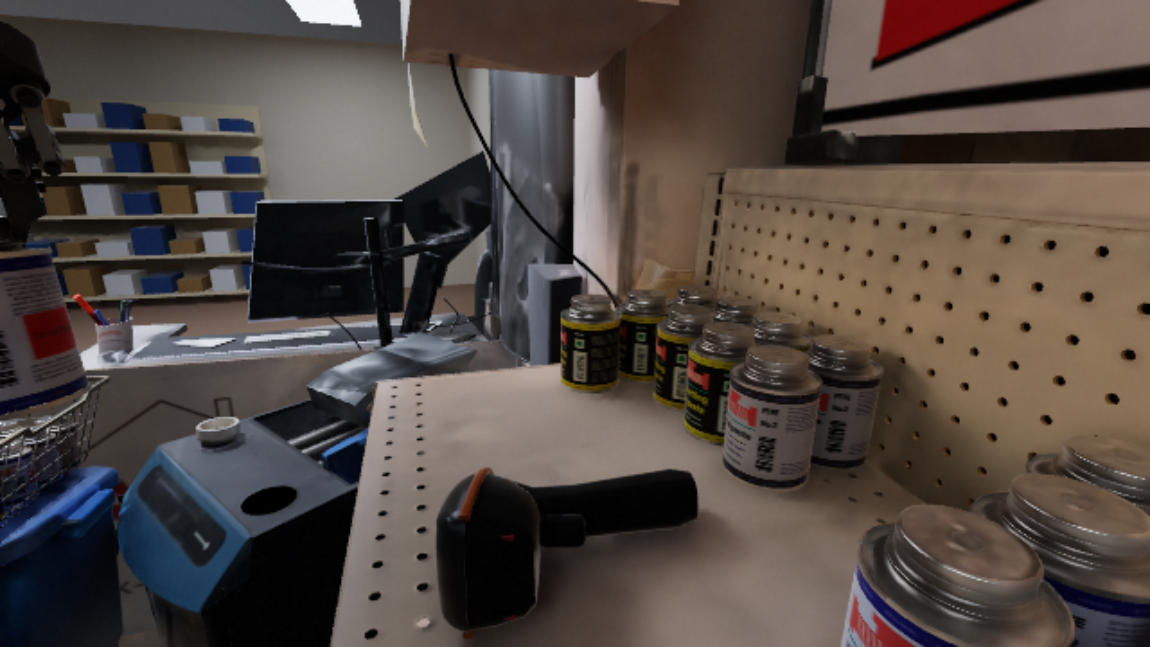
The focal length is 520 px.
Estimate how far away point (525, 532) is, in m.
0.252
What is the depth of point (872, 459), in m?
0.440
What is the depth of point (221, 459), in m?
1.050
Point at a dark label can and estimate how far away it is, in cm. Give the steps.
Pixel: (601, 345)
Edge pixels: (591, 294), (591, 393)
Size in pixels = 393 - 294 = 99 px
Real size ≈ 10.7 cm
Distance = focal length · real size / size in pixels = 520 · 10.7 / 99 = 56.2 cm
